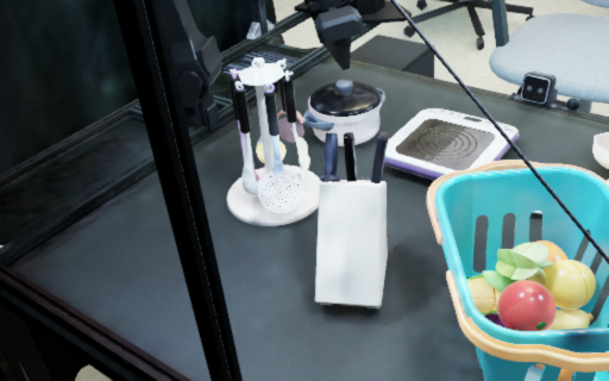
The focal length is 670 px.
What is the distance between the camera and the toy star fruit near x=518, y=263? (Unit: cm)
68.5 centimeters
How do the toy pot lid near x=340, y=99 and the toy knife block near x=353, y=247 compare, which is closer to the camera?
The toy knife block
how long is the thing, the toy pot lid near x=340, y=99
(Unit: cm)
11.1 centimeters
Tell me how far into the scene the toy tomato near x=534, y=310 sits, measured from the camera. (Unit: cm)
63.7 centimeters
